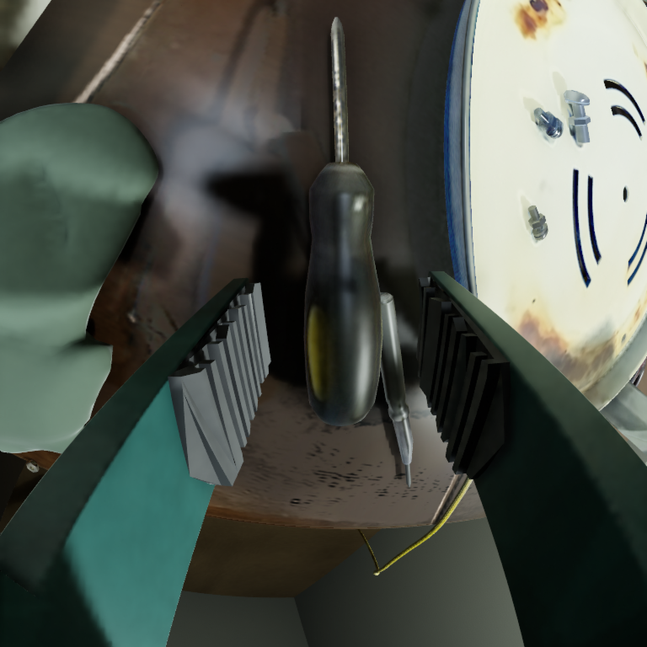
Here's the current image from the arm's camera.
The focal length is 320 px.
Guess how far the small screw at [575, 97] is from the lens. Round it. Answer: Roughly 8 centimeters
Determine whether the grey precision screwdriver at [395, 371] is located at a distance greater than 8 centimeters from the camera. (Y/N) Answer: Y
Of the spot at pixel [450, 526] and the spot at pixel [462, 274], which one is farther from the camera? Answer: The spot at pixel [450, 526]
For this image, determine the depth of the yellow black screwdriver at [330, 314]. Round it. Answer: Roughly 9 centimeters
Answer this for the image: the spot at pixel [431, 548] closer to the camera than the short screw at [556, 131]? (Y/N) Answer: N
